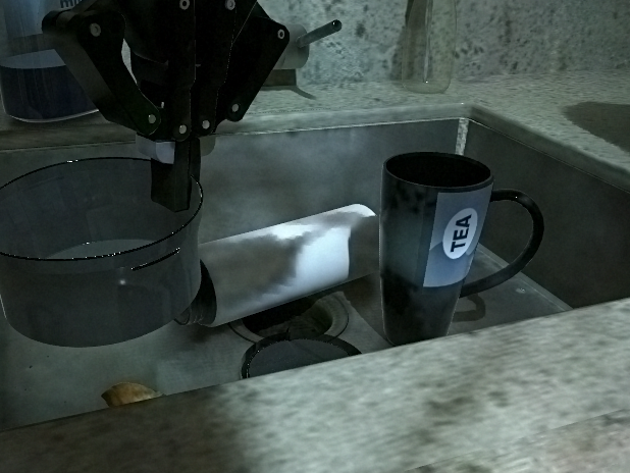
Input: Please report the distance between the lens and the black mug seen at [439, 191]. In cm, please.
Output: 50.9 cm
Input: Please report the distance between the lens and the spot at [115, 348]. In cm, please.
Output: 56.8 cm
Input: Please report the distance between the lens and the tap mixer seen at [297, 54]. In cm, please.
Output: 72.6 cm
Input: Please report the distance between the lens and the soap bottle seen at [426, 30]. In cm, please.
Output: 75.6 cm
Input: Please report the distance between the lens and the spot at [7, 377]. In cm, please.
Output: 51.9 cm
Input: Please report the distance between the lens and the spot at [542, 175]. In cm, please.
Output: 67.4 cm
